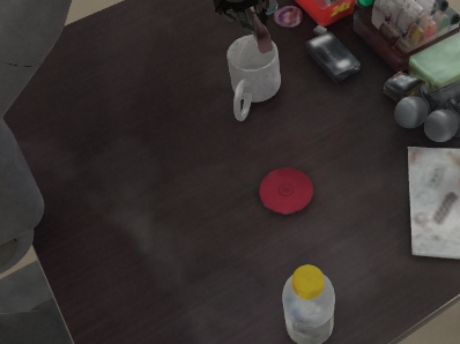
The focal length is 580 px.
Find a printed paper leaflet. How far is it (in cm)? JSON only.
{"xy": [444, 224], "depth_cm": 90.5}
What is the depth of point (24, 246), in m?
0.840
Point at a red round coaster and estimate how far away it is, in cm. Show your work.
Location: (289, 199)
Edge pixels: (258, 190), (313, 190)
Apparent span = 313 - 258 = 55 px
Actual span ≈ 9.0 cm
Depth = focal length * actual span / apparent span = 580 * 9.0 / 55 = 94.9 cm
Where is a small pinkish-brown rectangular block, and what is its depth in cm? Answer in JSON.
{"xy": [264, 35], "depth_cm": 96.8}
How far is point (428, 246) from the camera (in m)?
0.887
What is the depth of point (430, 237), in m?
0.895
